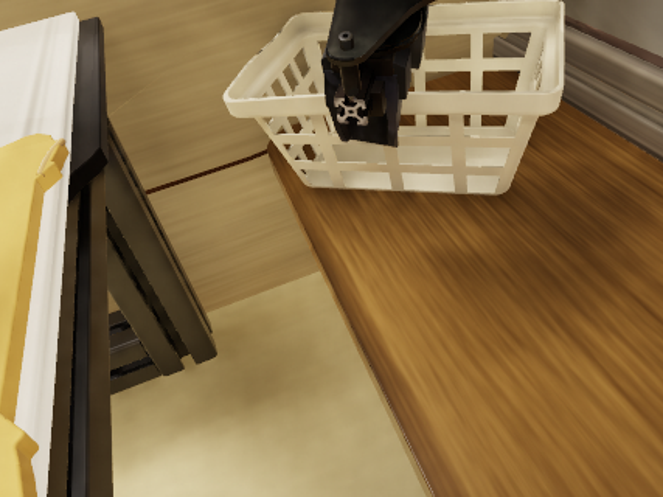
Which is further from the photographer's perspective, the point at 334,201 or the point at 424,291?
the point at 334,201

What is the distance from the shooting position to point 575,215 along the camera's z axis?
9.73 inches

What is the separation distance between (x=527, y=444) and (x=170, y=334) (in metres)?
0.276

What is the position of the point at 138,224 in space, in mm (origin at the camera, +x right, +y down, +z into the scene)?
(-107, -13, 319)

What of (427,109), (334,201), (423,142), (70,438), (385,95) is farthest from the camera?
(334,201)

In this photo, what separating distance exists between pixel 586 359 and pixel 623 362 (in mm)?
12

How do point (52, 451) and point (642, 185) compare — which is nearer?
point (52, 451)

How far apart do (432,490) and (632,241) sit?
0.445ft

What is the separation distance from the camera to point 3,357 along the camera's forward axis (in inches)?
3.93

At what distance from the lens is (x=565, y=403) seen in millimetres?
181

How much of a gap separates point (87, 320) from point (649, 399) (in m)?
0.174

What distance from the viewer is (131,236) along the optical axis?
12.67 inches

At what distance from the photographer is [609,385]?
18.3 cm

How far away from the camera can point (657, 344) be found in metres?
0.191

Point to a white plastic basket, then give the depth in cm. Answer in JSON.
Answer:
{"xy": [477, 149], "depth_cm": 29.7}

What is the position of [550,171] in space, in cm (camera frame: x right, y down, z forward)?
(10.9, -3.8, 27.4)

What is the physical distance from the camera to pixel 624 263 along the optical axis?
0.221m

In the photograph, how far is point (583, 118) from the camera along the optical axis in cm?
30.4
